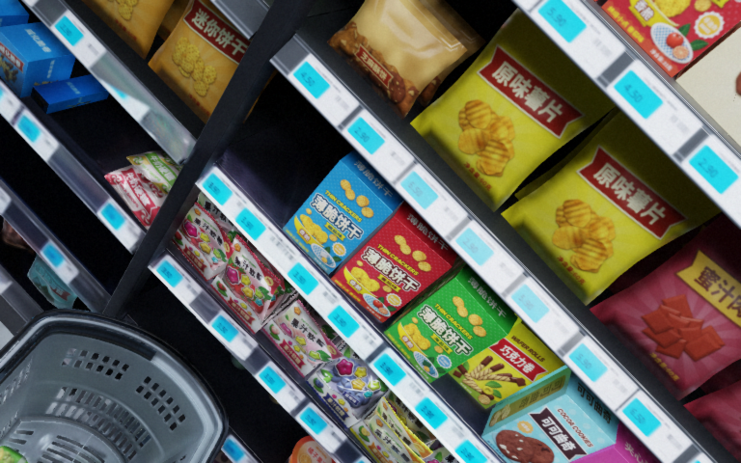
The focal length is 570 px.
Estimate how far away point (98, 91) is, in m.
1.001
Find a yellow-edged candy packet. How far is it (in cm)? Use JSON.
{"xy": [388, 441], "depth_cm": 83.9}
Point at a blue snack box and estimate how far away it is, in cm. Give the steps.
Pixel: (335, 219)
Edges: (316, 187), (366, 237)
Size in pixels = √((366 − 316)² + (237 − 187)²) = 71 px
True size ≈ 8.9 cm
Depth = focal length × true size ÷ size in pixels = 570 × 8.9 ÷ 71 = 71.5 cm
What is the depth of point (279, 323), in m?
0.898
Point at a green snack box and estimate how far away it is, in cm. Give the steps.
Pixel: (452, 305)
Edges: (426, 294), (474, 355)
Size in pixels = √((474 − 426)² + (355 − 294)²) = 78 px
True size ≈ 9.6 cm
Depth = focal length × true size ÷ size in pixels = 570 × 9.6 ÷ 78 = 70.2 cm
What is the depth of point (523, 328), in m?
0.710
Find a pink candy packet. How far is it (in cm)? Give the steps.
Pixel: (310, 331)
Edges: (287, 310), (327, 361)
Size in pixels = √((327 − 287)² + (361 − 310)²) = 65 px
True size ≈ 10.0 cm
Depth = focal length × true size ÷ size in pixels = 570 × 10.0 ÷ 65 = 87.7 cm
